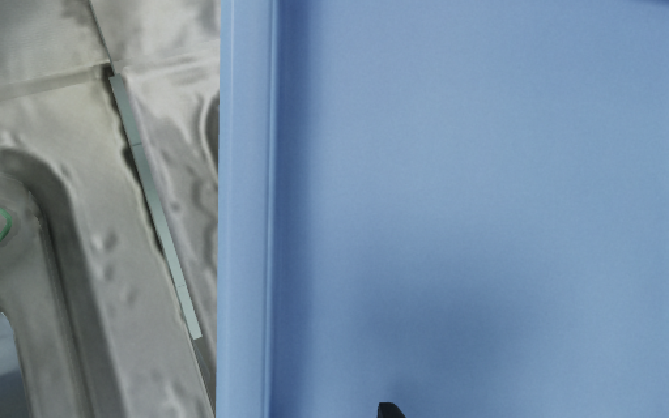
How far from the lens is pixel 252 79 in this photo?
0.257 feet

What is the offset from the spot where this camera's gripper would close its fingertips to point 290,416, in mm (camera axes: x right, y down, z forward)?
(-5, 2, 13)

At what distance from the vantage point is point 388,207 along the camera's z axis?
0.412ft

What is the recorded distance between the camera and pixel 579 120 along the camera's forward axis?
0.150 meters

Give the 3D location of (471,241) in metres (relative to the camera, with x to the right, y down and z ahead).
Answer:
(0.033, 0.008, 0.137)

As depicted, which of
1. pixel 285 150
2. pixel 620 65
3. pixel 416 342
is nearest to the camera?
pixel 285 150

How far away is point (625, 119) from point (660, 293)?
58mm

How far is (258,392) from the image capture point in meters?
0.084

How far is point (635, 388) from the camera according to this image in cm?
17.4

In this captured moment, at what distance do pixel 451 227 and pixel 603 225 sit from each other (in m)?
0.054

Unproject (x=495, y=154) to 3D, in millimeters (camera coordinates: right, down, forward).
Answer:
(40, -13, 138)

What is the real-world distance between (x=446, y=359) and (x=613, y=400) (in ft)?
0.225

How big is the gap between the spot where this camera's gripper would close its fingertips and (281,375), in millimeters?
15

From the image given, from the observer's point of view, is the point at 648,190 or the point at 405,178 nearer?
the point at 405,178

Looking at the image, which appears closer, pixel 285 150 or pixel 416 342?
pixel 285 150

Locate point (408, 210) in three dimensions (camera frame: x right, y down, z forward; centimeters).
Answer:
(1.7, 0.0, 12.8)

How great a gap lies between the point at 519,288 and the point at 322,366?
5.8cm

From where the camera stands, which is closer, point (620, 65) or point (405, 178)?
point (405, 178)

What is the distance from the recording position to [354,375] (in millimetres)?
126

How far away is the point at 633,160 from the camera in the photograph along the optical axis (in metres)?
0.162

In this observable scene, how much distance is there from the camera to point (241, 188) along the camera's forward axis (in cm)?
7.9

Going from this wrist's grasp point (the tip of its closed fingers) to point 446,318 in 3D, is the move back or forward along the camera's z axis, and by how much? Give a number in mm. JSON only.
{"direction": "forward", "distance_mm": 29}

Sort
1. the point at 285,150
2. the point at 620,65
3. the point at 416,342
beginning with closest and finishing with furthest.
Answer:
the point at 285,150, the point at 416,342, the point at 620,65

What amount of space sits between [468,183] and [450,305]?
30 mm

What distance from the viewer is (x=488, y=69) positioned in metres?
0.134

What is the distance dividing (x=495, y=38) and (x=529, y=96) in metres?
0.018
